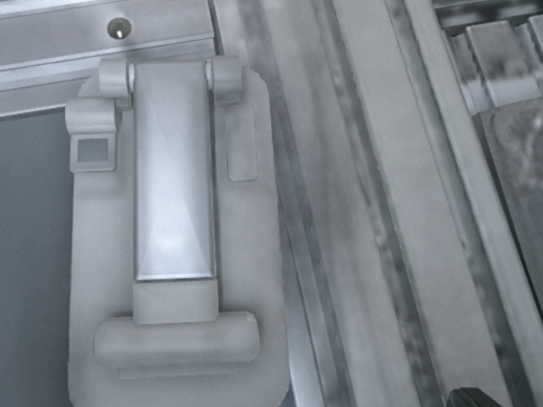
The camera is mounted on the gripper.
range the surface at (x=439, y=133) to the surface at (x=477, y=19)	3.4 inches
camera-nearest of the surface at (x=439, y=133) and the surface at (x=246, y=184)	The surface at (x=246, y=184)
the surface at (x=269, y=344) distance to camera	5.9 inches
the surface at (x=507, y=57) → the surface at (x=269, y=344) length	6.4 inches
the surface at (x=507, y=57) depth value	8.6 inches
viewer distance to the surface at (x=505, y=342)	7.4 inches
